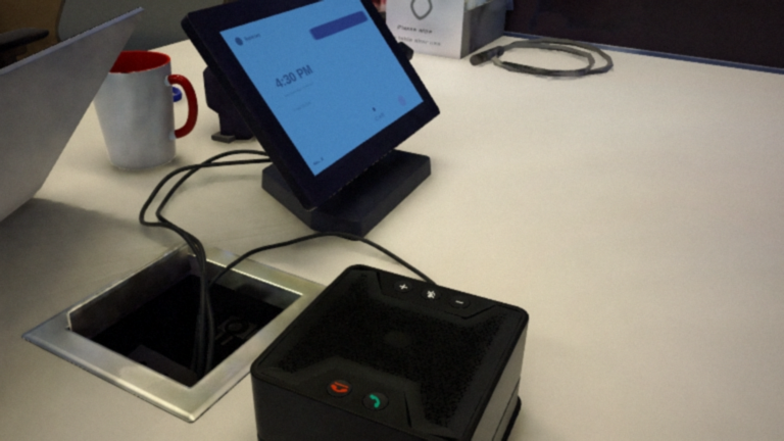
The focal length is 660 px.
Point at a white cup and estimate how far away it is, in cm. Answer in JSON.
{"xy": [133, 83], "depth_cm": 66.0}
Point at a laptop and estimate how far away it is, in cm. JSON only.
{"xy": [42, 95], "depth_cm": 46.7}
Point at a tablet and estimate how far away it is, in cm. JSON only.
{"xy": [360, 84], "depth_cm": 64.0}
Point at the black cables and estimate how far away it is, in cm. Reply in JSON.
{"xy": [201, 254], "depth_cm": 53.9}
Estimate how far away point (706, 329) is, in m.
0.485
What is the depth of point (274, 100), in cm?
54.0
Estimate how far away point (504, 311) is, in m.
0.381
